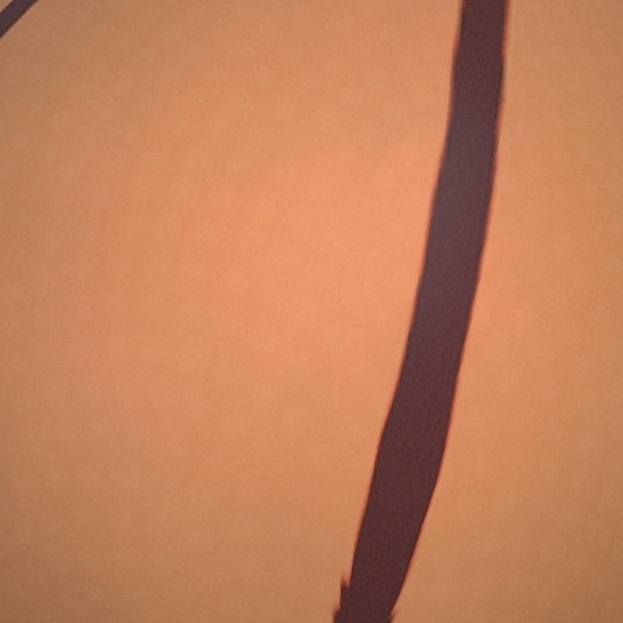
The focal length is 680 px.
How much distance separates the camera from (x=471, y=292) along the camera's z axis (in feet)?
0.135

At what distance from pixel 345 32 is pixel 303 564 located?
0.112 feet

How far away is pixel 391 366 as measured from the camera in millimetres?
40

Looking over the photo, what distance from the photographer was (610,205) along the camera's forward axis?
0.045 metres

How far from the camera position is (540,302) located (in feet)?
0.138

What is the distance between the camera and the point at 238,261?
0.134 feet

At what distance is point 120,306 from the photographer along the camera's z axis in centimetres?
4.2

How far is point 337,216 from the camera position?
0.135 ft

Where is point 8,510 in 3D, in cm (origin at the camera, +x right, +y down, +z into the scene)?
(-1.9, 1.3, 4.4)

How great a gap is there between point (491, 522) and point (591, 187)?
22 mm

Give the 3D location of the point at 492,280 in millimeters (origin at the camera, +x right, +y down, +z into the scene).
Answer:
(11, -2, 42)

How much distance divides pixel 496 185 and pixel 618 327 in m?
0.012

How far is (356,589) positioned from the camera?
4.1 centimetres

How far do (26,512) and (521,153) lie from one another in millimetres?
39

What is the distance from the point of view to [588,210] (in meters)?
0.044

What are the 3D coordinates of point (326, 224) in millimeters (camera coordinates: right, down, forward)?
(1, -5, 41)
